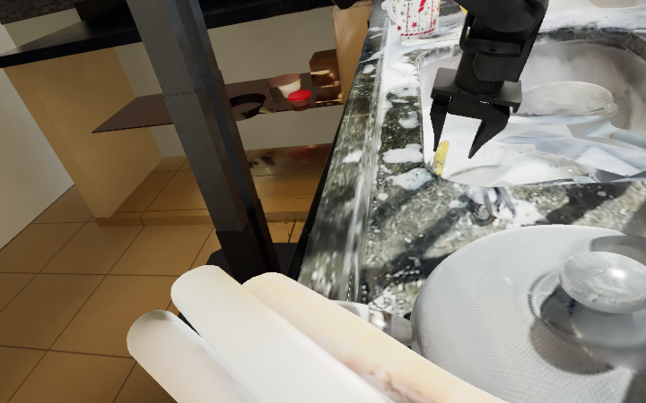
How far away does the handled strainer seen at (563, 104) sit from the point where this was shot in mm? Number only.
640

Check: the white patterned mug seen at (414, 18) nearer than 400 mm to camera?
Nope

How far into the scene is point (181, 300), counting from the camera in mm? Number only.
131

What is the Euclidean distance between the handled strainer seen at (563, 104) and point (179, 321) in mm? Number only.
667

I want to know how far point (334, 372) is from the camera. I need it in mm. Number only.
90

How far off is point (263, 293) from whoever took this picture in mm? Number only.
139

